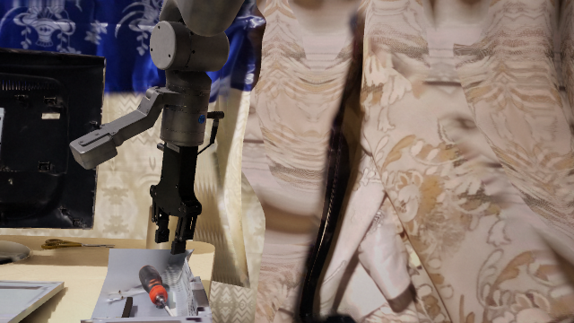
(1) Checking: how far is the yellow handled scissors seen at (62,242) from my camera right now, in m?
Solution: 1.19
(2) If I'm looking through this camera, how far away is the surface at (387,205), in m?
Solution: 1.29
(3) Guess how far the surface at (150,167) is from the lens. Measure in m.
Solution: 1.30
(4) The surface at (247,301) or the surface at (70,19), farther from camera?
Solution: surface at (247,301)
